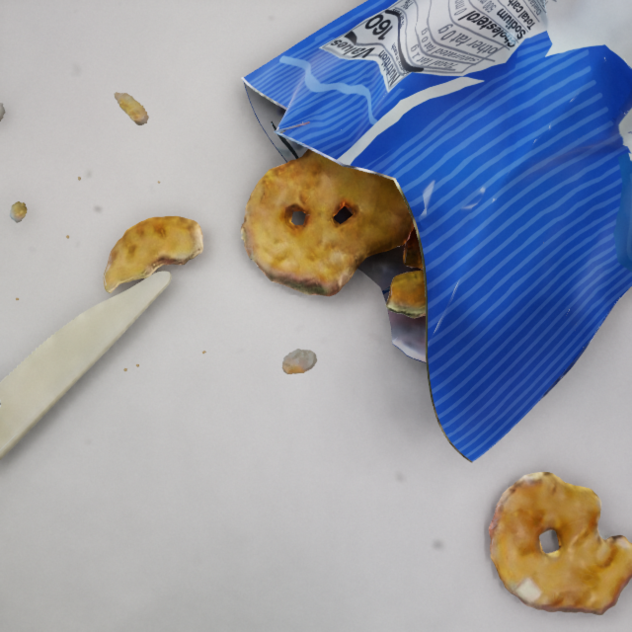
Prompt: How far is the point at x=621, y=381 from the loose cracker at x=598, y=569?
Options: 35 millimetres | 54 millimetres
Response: 54 millimetres

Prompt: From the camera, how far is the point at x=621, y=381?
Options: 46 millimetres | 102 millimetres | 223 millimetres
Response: 223 millimetres

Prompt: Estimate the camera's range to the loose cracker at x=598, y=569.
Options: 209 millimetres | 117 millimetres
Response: 209 millimetres

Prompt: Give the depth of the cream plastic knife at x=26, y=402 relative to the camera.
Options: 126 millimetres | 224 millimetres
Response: 224 millimetres

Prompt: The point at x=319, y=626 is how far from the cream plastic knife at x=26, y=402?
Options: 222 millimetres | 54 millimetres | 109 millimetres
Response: 109 millimetres

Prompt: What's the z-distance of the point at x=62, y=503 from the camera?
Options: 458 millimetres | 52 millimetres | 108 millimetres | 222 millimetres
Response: 222 millimetres

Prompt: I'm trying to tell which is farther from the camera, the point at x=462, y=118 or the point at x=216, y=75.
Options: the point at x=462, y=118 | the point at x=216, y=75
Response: the point at x=216, y=75

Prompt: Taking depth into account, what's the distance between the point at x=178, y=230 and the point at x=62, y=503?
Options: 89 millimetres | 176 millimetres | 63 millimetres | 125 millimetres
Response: 89 millimetres

